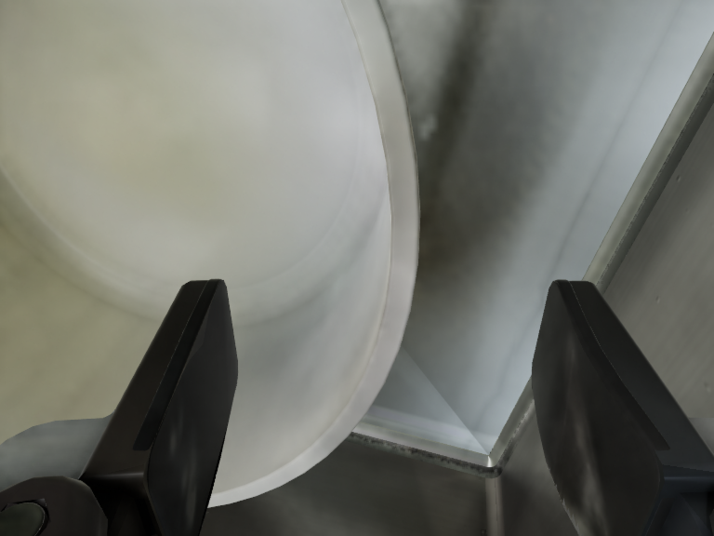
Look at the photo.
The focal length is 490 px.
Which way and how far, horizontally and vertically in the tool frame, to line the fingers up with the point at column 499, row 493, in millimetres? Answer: right by 76 millimetres, then down by 201 millimetres
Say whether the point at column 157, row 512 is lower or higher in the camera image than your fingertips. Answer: lower
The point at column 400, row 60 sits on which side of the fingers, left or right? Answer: right
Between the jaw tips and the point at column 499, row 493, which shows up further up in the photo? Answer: the jaw tips
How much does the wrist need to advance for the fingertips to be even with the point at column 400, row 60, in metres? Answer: 0.136 metres
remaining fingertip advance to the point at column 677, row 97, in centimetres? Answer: 11.4 centimetres
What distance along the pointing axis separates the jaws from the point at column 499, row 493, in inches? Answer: 4.1 inches
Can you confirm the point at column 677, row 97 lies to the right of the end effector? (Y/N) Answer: Y
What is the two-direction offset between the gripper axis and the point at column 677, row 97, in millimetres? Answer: right by 112 millimetres, then up by 14 millimetres
